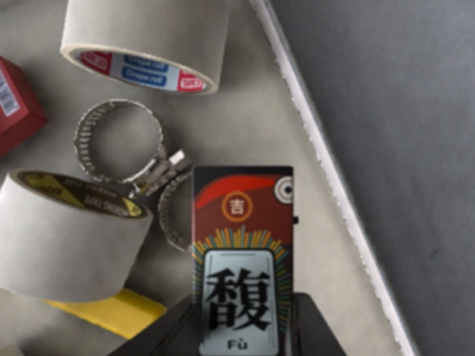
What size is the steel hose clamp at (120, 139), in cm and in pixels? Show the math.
Physical span: about 4.3 cm
Edge pixels: (94, 106), (158, 187)
Apparent span = sqrt((158 - 94)^2 + (187 - 106)^2) = 103 px
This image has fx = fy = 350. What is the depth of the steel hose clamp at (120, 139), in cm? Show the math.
Distance from the camera = focal length * physical span / apparent span = 350 * 4.3 / 103 = 14.6 cm
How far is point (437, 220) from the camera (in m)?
0.16
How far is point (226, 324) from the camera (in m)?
0.08
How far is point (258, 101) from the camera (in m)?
0.16
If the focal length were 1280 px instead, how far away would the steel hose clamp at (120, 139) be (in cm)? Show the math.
Distance from the camera = focal length * physical span / apparent span = 1280 * 4.3 / 103 = 53.4 cm
